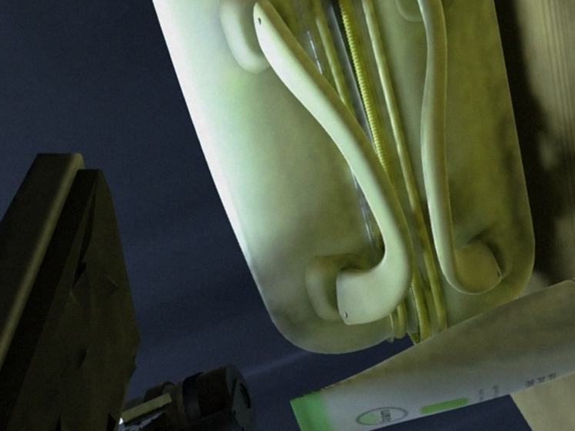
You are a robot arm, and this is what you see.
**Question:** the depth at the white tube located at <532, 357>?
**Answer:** Estimated at 39.2 centimetres.

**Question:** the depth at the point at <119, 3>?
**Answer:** Estimated at 120.1 centimetres.

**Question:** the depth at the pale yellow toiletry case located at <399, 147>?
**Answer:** Estimated at 42.8 centimetres.

